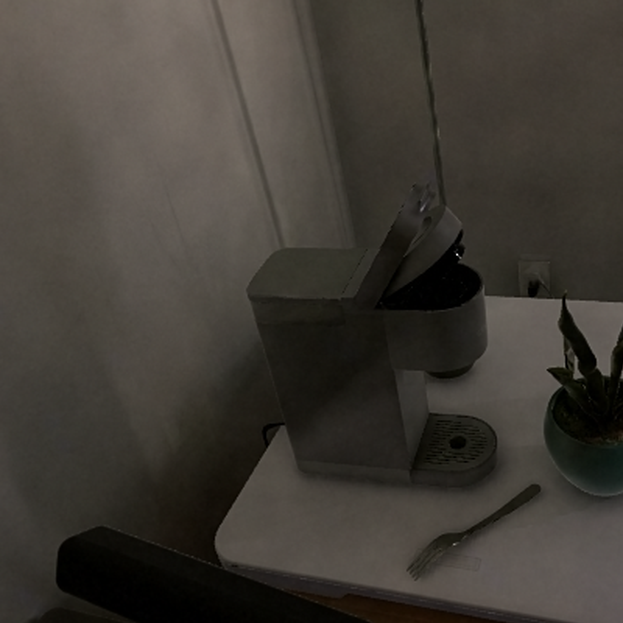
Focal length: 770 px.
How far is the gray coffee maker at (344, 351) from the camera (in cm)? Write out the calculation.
Real size: about 28.1 cm
Endpoints: (269, 373), (485, 311)
Apparent size = sqrt((485 - 269)^2 + (373 - 311)^2) = 225 px
Distance = focal length * real size / apparent size = 770 * 28.1 / 225 = 96.2 cm
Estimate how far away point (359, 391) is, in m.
0.930
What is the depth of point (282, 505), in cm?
100.0
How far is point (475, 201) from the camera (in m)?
1.704
